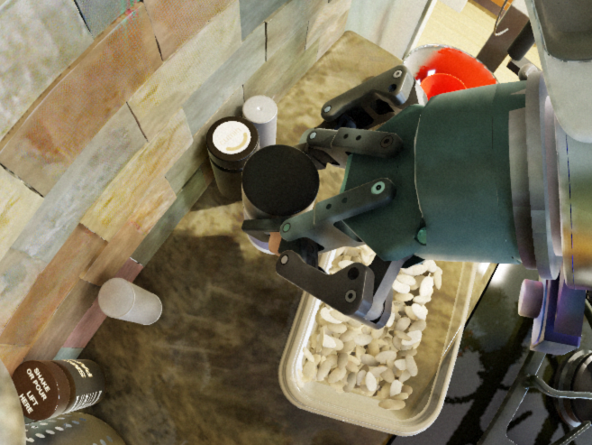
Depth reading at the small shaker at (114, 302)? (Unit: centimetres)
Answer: 27.3 centimeters
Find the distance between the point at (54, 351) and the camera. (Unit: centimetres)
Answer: 28.0 centimeters
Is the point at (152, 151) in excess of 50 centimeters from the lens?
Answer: no
